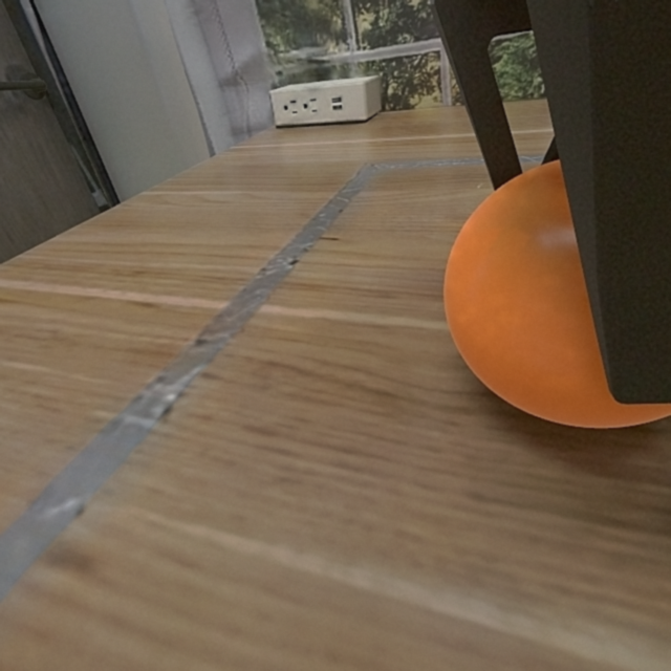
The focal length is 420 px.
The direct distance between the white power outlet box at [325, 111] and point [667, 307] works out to 23.1 in.
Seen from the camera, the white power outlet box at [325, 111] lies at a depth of 22.3 in.
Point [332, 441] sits 5.4 in from the camera.
